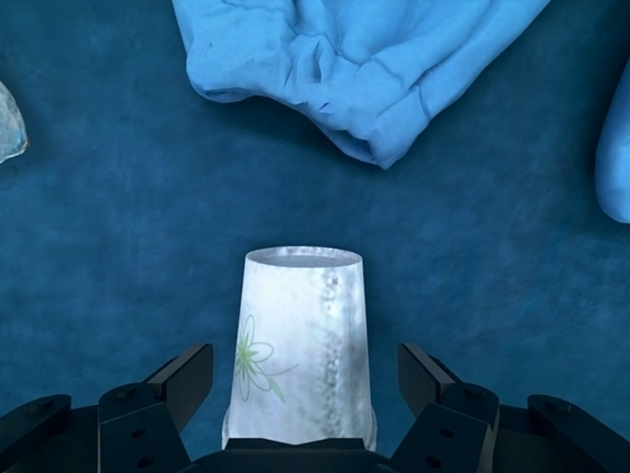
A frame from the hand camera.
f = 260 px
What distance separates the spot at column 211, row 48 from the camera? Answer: 8.8 centimeters
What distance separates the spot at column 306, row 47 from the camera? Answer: 9.3 centimeters
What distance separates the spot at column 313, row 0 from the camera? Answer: 9.7 centimeters
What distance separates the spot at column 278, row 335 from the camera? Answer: 9.5 centimeters
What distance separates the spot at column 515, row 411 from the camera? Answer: 7.4 centimeters
